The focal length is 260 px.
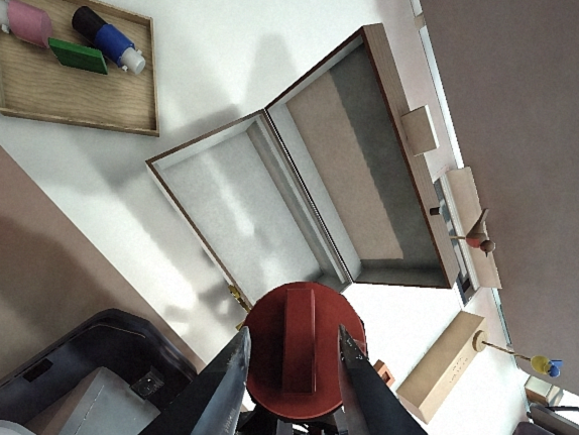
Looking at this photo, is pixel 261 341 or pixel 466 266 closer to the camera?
pixel 261 341

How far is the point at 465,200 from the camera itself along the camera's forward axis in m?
0.610

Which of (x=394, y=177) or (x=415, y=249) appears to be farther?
(x=415, y=249)

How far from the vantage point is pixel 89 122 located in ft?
1.052

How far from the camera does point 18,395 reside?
2.469 ft

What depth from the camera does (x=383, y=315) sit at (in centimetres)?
53.0

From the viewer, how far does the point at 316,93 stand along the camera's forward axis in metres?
0.319

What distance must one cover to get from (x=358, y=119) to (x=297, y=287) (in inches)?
9.29

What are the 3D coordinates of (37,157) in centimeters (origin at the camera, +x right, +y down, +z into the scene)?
(-26.8, -5.9, 31.7)

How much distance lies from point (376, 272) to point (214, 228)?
0.252m

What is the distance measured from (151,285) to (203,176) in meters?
0.162

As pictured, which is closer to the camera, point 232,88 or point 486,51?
point 232,88

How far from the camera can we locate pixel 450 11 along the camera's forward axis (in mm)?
504

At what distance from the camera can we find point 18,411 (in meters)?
0.750

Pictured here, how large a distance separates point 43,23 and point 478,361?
111.5 cm

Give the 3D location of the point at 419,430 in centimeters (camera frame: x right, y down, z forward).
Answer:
(3.1, 5.1, 5.3)

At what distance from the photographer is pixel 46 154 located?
320 mm
